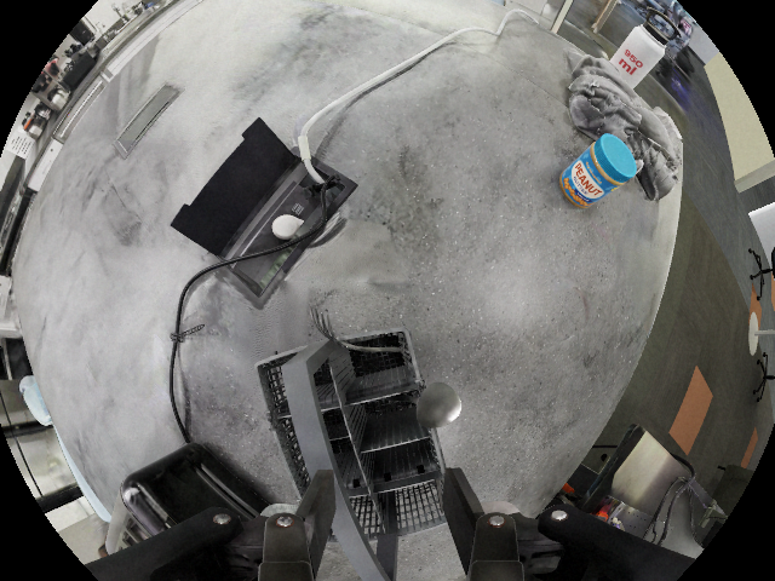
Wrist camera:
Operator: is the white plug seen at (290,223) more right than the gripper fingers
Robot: No
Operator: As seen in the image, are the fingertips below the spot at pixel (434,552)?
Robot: No
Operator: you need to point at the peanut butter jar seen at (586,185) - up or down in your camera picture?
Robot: up
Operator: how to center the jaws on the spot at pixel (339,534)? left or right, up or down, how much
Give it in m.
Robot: left by 0.031; down by 0.062
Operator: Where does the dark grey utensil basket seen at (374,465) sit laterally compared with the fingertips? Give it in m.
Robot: left by 0.016
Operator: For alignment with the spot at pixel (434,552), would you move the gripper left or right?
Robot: right
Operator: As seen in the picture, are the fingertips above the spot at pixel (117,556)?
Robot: Yes
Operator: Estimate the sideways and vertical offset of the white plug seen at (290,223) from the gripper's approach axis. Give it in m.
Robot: left by 0.143; up by 0.223
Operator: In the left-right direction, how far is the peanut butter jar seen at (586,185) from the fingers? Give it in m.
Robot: right by 0.294
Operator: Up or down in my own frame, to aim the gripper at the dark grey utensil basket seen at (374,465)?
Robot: down
